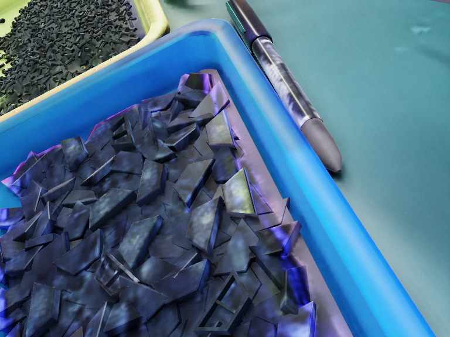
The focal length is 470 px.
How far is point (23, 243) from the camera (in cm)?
22.0
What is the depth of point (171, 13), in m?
0.322
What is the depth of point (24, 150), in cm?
26.0
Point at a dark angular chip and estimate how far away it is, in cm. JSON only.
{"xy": [142, 241], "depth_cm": 18.7}
